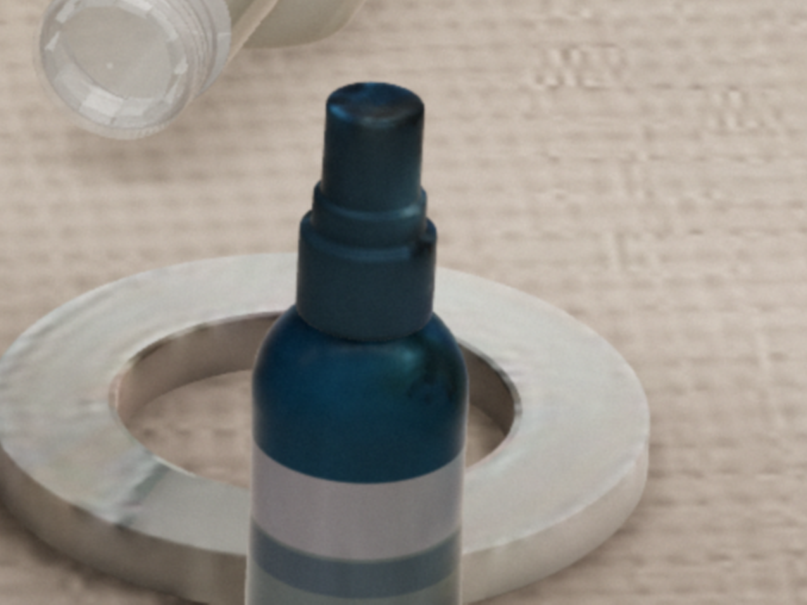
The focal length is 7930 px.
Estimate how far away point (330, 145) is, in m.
1.391
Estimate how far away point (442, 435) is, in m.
1.405
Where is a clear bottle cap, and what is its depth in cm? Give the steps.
Pixel: (150, 69)
Opposite edges: (50, 2), (189, 102)
Size in pixels = √((189 - 50)² + (102 - 2)²) = 171 px
True size ≈ 3.6 cm
Distance from the camera = focal length · true size / size in pixels = 7930 · 3.6 / 171 = 166.9 cm
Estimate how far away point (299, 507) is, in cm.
140.7
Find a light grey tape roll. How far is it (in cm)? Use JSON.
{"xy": [175, 531], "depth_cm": 154.1}
